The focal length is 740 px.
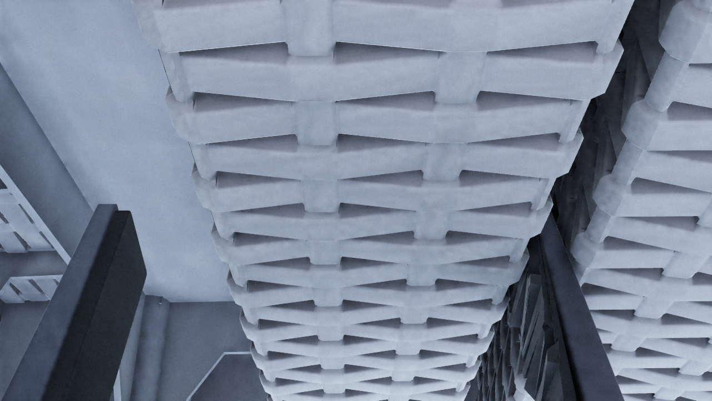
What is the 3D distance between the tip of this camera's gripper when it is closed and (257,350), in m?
0.034

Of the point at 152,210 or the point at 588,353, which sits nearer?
the point at 588,353

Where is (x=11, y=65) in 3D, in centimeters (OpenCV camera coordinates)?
(-8.7, -3.4, 18.6)

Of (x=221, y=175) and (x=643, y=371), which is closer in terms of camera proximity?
(x=221, y=175)

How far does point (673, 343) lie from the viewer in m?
0.159

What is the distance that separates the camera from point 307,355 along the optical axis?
170 millimetres

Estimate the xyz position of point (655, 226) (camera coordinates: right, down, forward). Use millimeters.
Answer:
(50, 4, 123)

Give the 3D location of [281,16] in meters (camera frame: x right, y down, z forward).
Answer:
(-0.009, -0.021, 0.085)

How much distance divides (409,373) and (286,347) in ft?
0.113

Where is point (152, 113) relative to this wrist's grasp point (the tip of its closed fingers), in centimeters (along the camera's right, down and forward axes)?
(-5.0, -3.3, 4.8)

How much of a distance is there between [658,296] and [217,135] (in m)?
0.091

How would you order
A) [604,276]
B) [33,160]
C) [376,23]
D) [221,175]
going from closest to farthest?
[376,23] < [221,175] < [604,276] < [33,160]

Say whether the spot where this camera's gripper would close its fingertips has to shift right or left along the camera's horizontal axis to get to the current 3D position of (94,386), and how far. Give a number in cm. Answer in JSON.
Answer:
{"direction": "left", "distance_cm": 3.9}

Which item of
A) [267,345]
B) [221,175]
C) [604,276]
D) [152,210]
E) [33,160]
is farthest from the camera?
[152,210]

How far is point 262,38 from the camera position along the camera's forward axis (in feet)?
0.288

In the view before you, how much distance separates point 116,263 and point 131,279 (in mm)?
10

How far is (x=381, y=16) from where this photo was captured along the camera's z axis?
85 mm

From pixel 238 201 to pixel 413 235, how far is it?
32mm

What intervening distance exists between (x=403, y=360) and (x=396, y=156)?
0.258 feet

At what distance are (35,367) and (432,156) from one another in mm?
72

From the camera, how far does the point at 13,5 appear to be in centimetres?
16.9

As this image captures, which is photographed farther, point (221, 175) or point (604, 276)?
point (604, 276)

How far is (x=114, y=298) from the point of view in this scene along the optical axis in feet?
0.458

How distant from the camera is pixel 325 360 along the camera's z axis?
175mm

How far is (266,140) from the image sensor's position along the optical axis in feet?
0.347

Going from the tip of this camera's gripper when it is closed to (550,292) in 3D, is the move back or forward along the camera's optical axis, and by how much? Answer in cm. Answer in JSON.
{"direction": "back", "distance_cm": 2.4}

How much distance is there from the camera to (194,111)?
0.319ft
